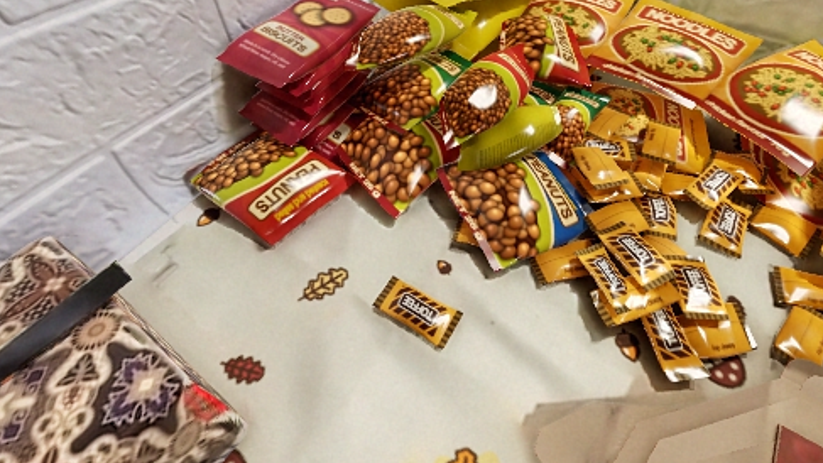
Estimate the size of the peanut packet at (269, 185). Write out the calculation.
Real size ≈ 7.5 cm
Endpoints: (241, 222), (300, 145)
Size in the image = sqrt((300 - 241)^2 + (222 - 145)^2) = 97 px
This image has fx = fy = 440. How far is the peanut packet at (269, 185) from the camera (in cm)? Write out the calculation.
Distance from the camera = focal length * real size / size in the image = 440 * 7.5 / 97 = 34.0 cm
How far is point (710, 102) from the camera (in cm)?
35.6
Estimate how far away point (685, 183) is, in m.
0.35
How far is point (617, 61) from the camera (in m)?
0.38
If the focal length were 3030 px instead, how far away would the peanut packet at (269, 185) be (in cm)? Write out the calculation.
Distance from the camera = focal length * real size / size in the image = 3030 * 7.5 / 97 = 234.3 cm
